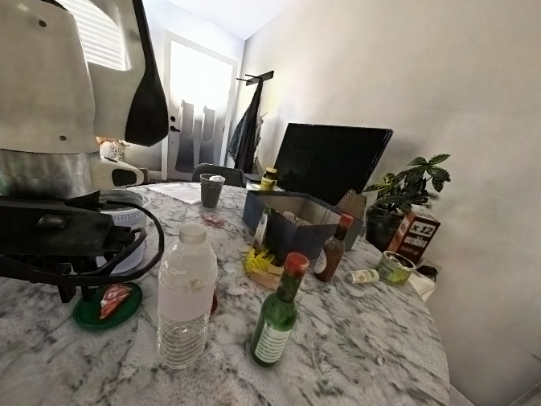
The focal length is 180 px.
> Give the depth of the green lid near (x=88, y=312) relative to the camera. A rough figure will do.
24 cm
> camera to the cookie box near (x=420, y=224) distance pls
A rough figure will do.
70 cm
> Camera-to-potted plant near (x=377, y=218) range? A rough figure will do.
86 cm
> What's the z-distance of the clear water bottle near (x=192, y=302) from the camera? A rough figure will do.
18 cm
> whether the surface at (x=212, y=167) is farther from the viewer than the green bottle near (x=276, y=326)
yes
